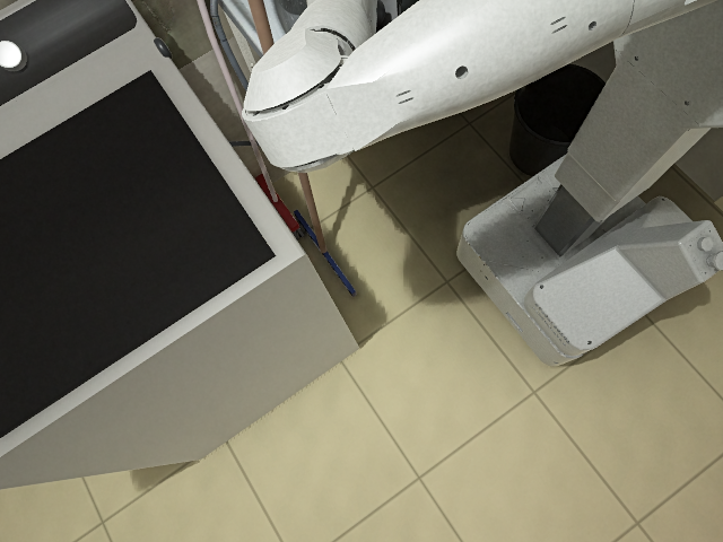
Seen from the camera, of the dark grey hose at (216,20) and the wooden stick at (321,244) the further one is the wooden stick.
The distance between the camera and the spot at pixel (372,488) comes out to 1.52 metres.
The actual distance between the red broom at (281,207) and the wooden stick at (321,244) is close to 0.21 metres.
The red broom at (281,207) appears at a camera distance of 1.71 metres.
